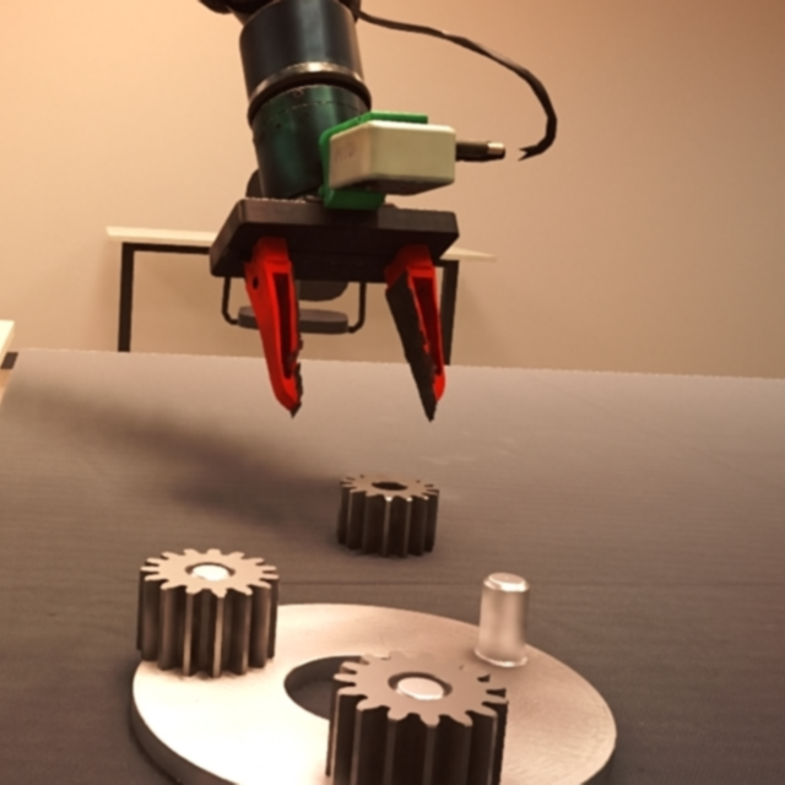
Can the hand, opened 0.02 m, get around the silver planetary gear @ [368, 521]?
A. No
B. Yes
A
